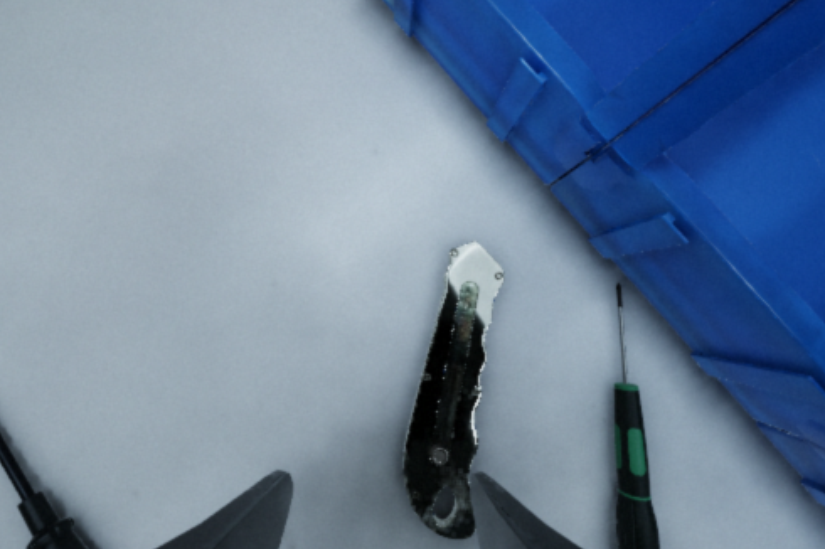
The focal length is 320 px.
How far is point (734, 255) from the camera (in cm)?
11.3
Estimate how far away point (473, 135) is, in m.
0.173
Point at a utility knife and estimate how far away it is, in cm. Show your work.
Location: (452, 452)
Edge pixels: (435, 531), (468, 242)
Size in the image = √((468 - 435)² + (531 - 242)²) = 291 px
Actual size ≈ 14.0 cm
Depth = focal length × actual size / size in the image = 320 × 14.0 / 291 = 15.4 cm
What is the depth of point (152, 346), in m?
0.168
